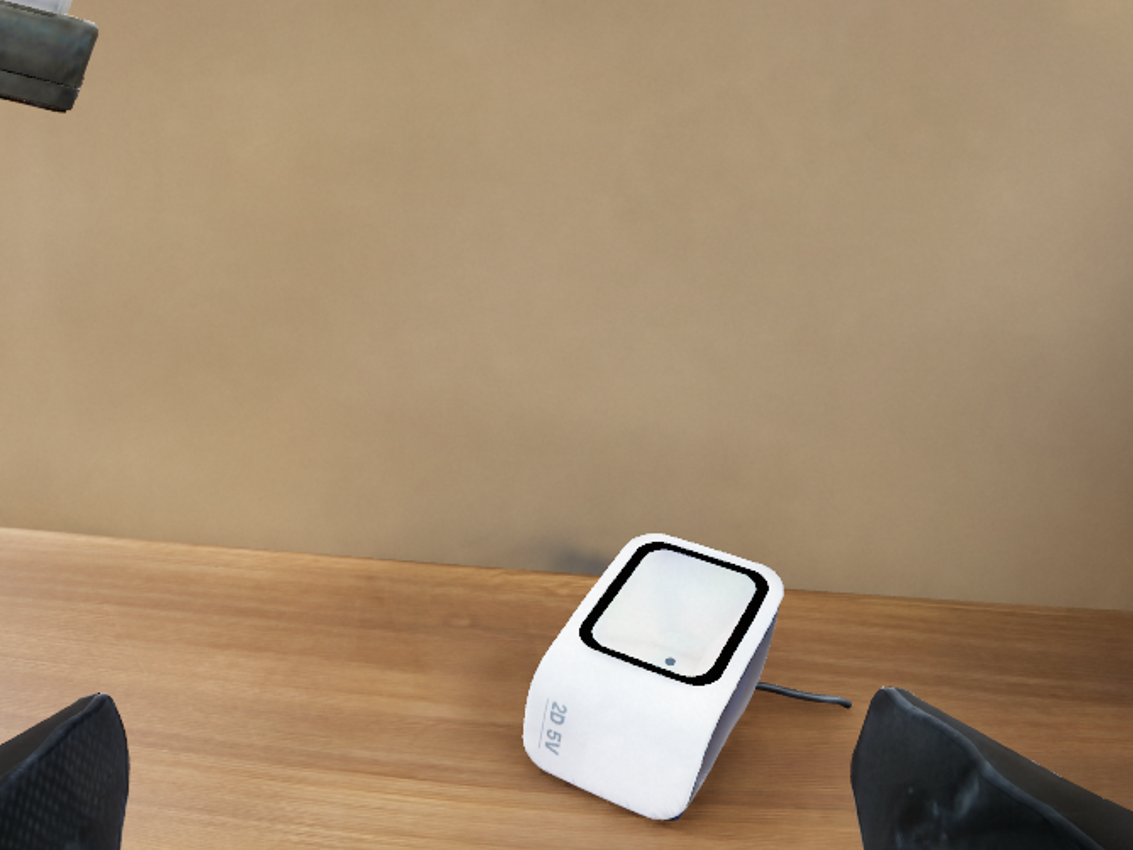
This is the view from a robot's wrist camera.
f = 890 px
- Any idea how wide the white electronic gadget seen at column 656, row 712 is in millimetres? Tell me briefly.
- Close to 97 mm.
- So how far away from us is the white electronic gadget seen at column 656, row 712 in this picture in millimetres? Answer in a sentence.
- It's about 375 mm away.
